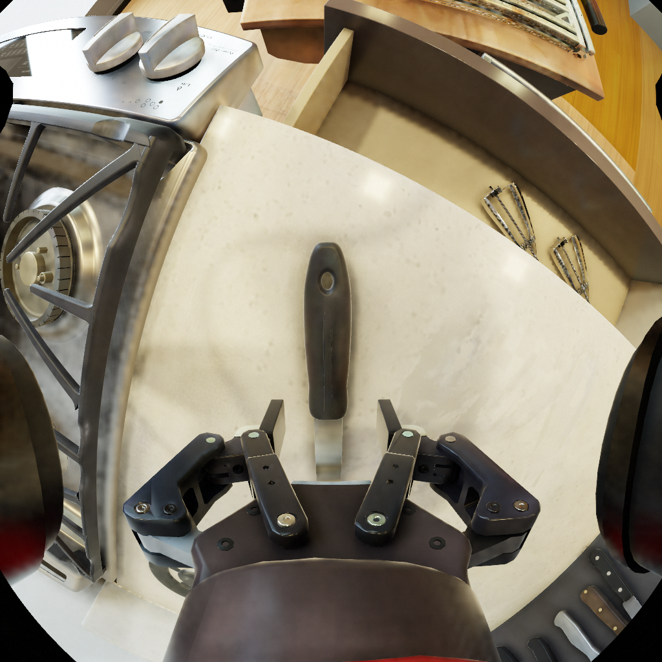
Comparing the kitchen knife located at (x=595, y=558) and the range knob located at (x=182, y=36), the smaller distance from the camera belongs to the range knob.
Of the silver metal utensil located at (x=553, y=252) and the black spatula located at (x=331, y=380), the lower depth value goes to the black spatula.
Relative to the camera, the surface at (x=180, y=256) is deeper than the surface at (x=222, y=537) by 131 mm.
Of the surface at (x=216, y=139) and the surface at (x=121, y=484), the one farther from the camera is the surface at (x=121, y=484).
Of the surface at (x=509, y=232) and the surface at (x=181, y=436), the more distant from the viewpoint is the surface at (x=509, y=232).
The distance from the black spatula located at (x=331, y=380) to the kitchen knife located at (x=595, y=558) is 513 mm.
